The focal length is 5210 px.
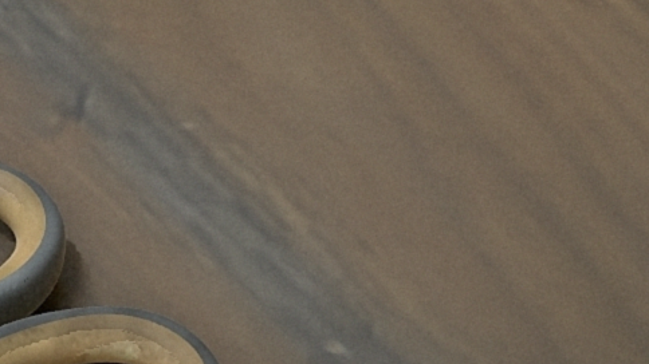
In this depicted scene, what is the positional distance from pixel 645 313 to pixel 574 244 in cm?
2.1

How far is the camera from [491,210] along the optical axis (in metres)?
0.92

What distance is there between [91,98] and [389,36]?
0.06 metres

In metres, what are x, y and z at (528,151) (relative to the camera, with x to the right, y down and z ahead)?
(0.036, -0.005, 0.927)

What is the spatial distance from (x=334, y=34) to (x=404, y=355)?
0.275ft

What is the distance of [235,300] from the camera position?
0.90m

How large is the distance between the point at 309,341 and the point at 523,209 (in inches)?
2.02

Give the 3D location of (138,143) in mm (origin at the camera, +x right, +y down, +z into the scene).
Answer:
(-33, -7, 924)

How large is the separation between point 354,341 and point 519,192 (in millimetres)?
49

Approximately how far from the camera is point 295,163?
922 millimetres

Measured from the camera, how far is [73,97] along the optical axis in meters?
0.93

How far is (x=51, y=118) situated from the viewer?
928mm

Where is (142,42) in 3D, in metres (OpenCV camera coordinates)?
(-0.033, -0.025, 0.944)

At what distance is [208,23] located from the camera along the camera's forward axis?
949mm

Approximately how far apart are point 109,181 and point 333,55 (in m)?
0.05

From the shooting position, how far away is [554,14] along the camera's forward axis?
955 mm

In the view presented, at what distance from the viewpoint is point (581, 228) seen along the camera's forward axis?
0.91 m

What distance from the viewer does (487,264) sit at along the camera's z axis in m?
0.91
